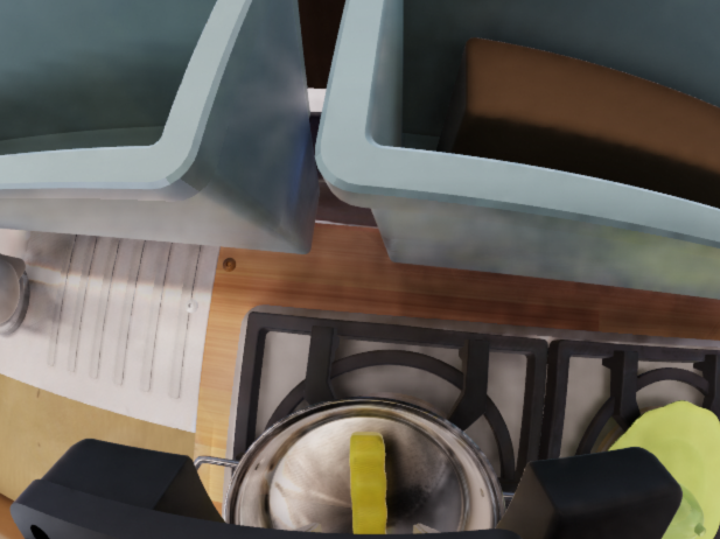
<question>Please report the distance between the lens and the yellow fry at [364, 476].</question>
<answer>13.9 centimetres</answer>
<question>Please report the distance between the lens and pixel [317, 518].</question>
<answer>14.6 centimetres</answer>
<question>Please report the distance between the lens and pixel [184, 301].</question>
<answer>20.2 centimetres</answer>
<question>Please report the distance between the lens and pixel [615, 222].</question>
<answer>3.3 centimetres</answer>
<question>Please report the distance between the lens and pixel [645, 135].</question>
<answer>6.5 centimetres</answer>
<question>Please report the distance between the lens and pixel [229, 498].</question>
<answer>12.3 centimetres</answer>
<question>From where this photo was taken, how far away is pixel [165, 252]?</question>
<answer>20.8 centimetres</answer>
